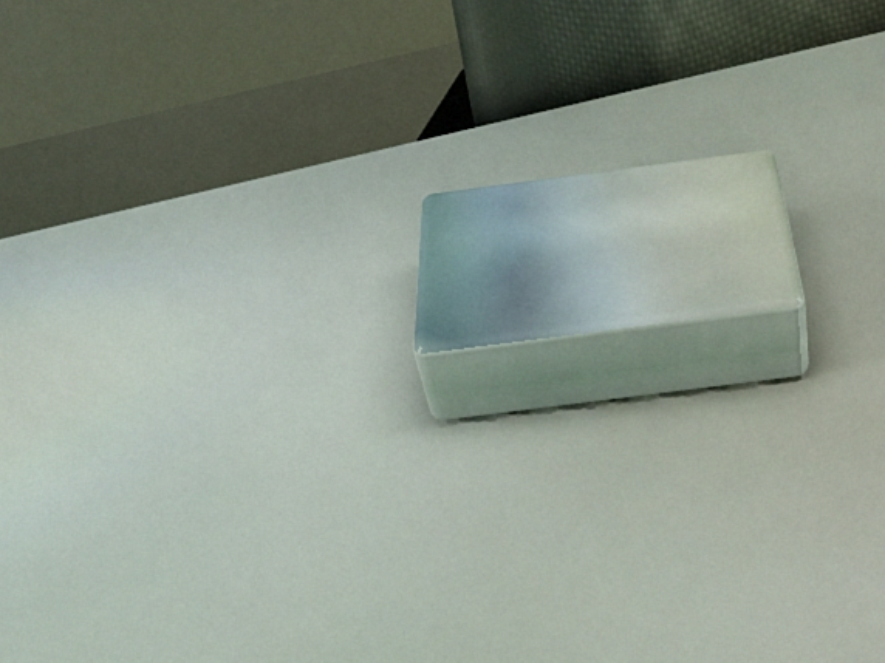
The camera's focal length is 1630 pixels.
<question>The flat white box — real length? Reply in plain English.</question>
<answer>The overall length of the flat white box works out to 122 mm.</answer>
